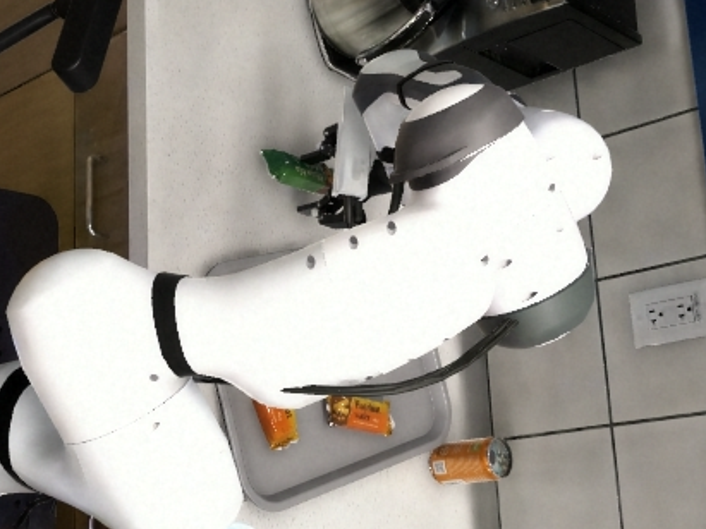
> How far into the scene is the orange yellow packet at (337,409), counting from the camera?
I'd estimate 5.3 feet.
> Need depth of the green packet at (286,165) from the camera.
Looks like 5.3 feet.
> How far back from the lens is the surface at (660,222)?
Maybe 5.7 feet.
> Does the steel coffee carafe at (375,12) lie farther from the camera than the surface at (701,23)?
Yes.
